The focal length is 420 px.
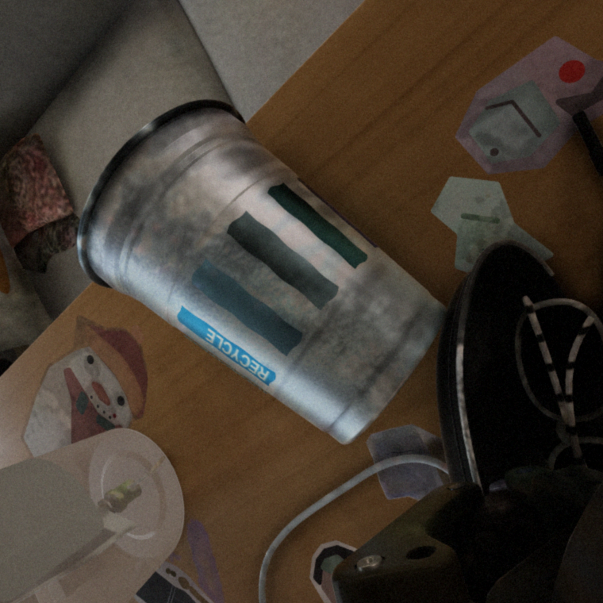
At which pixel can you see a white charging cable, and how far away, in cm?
(351, 482), 21.7 cm

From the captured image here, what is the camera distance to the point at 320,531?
0.761 feet

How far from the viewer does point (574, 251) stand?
167 mm

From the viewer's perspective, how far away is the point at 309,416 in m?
0.156

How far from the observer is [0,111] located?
3.265ft

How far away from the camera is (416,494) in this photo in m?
0.207

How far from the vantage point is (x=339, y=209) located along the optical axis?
0.677 ft

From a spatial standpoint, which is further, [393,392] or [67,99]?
[67,99]

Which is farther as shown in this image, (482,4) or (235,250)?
(482,4)

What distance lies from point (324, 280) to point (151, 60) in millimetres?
959

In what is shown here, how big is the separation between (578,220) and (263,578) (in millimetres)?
232

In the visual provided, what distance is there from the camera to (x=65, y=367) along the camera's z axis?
0.996ft

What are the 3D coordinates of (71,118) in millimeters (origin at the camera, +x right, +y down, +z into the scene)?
(-558, -445, 995)

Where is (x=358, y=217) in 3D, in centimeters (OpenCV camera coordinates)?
(2.8, -4.2, 20.3)

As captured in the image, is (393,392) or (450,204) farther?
(450,204)

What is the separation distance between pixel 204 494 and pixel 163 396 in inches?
2.45

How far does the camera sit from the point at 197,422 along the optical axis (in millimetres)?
259

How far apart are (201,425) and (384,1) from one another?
0.244 meters
